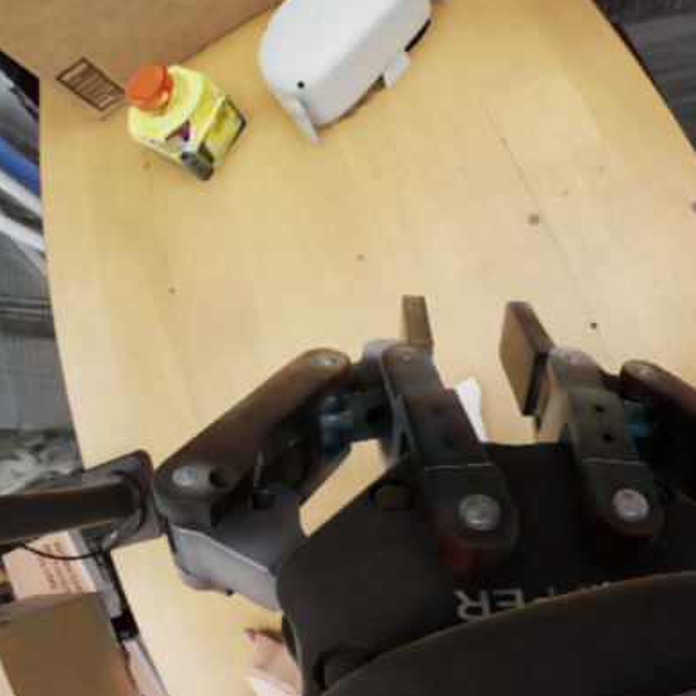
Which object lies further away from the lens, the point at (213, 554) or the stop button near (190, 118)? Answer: The stop button near (190, 118) is the more distant one.
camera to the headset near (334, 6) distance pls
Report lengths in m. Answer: 0.340 meters.
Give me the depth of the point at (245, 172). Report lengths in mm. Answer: Roughly 433 millimeters.
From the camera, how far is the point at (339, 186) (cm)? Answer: About 40.7 centimeters from the camera.
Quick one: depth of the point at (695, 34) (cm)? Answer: About 111.5 centimeters from the camera.
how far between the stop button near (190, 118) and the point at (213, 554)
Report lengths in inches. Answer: Looks like 14.7 inches.
